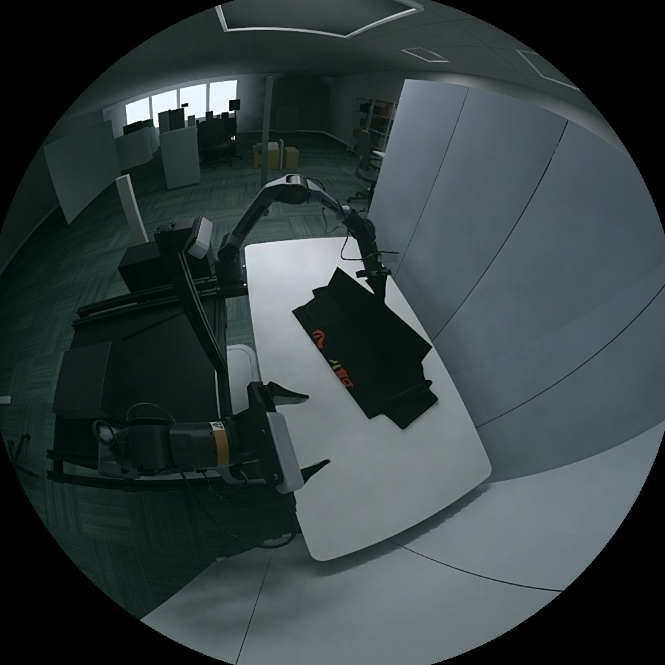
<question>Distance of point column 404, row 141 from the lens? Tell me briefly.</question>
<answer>The depth of point column 404, row 141 is 29.9 in.</answer>
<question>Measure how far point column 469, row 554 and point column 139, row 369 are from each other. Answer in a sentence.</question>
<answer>The distance separating point column 469, row 554 and point column 139, row 369 is roughly 38.5 in.</answer>
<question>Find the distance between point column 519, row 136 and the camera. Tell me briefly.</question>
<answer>The camera depth at point column 519, row 136 is 13.2 in.</answer>
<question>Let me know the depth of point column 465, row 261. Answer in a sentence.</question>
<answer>From the viewpoint of this photo, point column 465, row 261 is 26.6 in away.</answer>
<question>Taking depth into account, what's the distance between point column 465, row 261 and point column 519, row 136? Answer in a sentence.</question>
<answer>Point column 519, row 136 lies at a distance from point column 465, row 261 of about 17.6 in.</answer>
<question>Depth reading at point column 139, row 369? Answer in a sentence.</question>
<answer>The distance from the camera to point column 139, row 369 comes out to 22.5 in.</answer>
